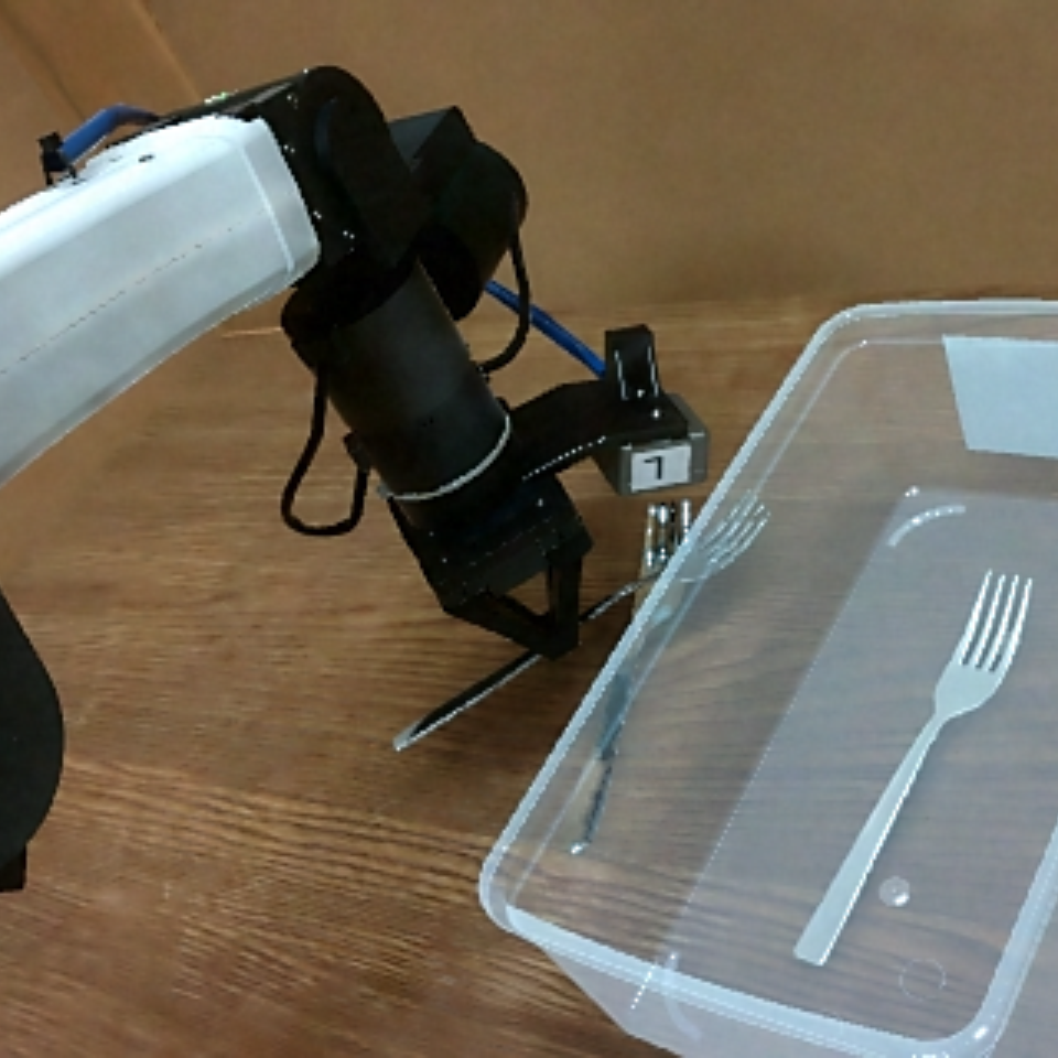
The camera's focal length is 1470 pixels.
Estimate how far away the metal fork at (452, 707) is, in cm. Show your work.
True span ~ 7.6 cm
Edges: (393, 745), (536, 654)
Span in the image = sqrt((536 - 393)**2 + (745 - 654)**2) = 169 px
Distance from the camera = focal length * true span / span in the image = 1470 * 7.6 / 169 = 66.1 cm
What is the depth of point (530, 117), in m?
0.83
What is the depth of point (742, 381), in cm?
80.6
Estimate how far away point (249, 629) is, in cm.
81.5
